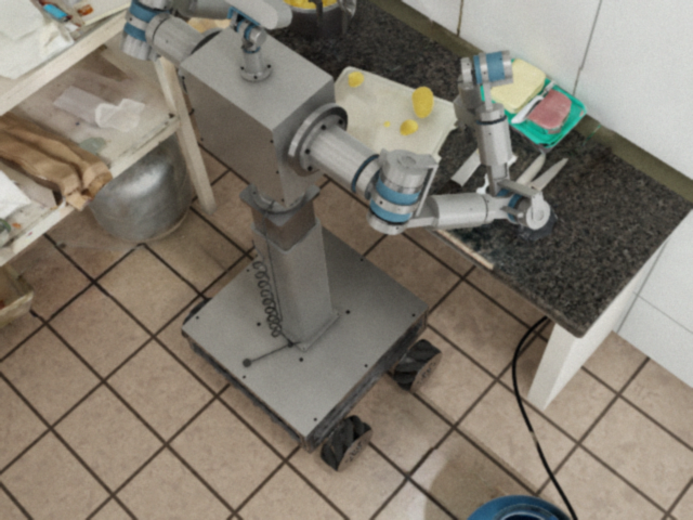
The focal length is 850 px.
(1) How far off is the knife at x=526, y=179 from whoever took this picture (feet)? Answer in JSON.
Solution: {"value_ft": 7.3}
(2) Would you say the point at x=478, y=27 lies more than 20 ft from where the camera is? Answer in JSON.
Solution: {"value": false}
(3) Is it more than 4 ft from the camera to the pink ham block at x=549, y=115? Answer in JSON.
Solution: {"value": true}
